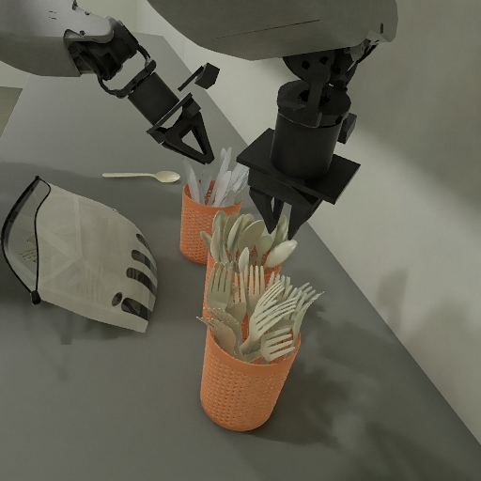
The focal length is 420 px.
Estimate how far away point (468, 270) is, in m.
0.49
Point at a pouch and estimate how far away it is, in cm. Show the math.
Location: (88, 249)
Edges: (3, 224), (155, 293)
Span in pixels = √((155 - 3)² + (293 - 224)²) = 167 px
Actual span ≈ 22.1 cm
Distance = focal length × actual span / span in pixels = 420 × 22.1 / 167 = 55.6 cm
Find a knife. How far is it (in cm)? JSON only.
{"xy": [219, 200], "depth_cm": 63.9}
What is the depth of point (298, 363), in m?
0.53
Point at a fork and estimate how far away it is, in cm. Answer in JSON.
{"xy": [232, 307], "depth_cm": 43.5}
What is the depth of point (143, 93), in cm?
60.7
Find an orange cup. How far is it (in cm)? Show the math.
Location: (221, 400)
Edges: (203, 373), (283, 382)
Span in pixels = √((283 - 203)² + (382 - 373)²) = 81 px
Actual span ≈ 8.2 cm
Distance = focal length × actual span / span in pixels = 420 × 8.2 / 81 = 42.5 cm
